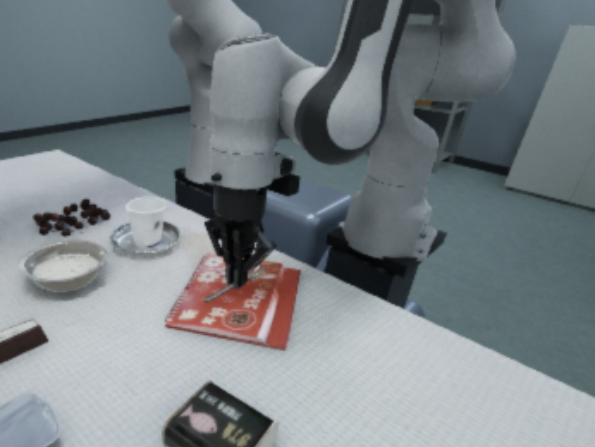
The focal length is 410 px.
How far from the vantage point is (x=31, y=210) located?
2.729 ft

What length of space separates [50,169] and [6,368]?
77.5 cm

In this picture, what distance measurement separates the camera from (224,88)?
48.4 cm

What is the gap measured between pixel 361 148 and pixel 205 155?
0.637 metres

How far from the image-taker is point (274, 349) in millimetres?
561

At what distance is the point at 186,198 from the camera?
42.93 inches

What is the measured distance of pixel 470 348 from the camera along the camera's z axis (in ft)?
2.074

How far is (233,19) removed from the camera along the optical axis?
2.880ft

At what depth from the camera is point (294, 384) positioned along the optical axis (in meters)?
0.511

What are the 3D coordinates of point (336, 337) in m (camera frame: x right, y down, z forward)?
(0.050, 0.172, 0.605)

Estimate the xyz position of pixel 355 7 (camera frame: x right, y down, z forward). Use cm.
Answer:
(5.0, -21.3, 43.9)

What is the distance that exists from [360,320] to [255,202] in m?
0.259

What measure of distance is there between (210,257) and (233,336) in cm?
21.5

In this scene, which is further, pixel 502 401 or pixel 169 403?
pixel 502 401

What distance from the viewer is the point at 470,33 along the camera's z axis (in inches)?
26.04
